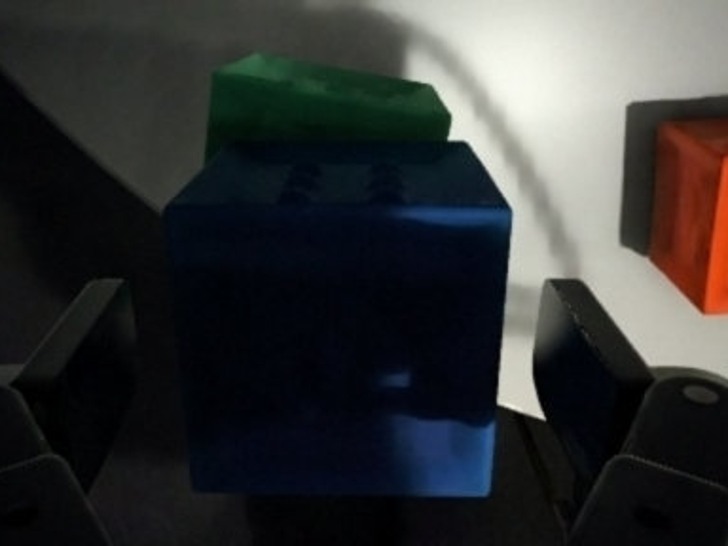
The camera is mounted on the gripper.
Query: Give me the depth of the spot at (x=596, y=355).
Result: 10.2 cm.
Query: Give me the depth of the blue block at (x=296, y=344).
Result: 11.7 cm.
Query: Give me the depth of the spot at (x=200, y=351).
Result: 11.7 cm.
Query: Give me the depth of the spot at (x=86, y=215).
Result: 103.8 cm.
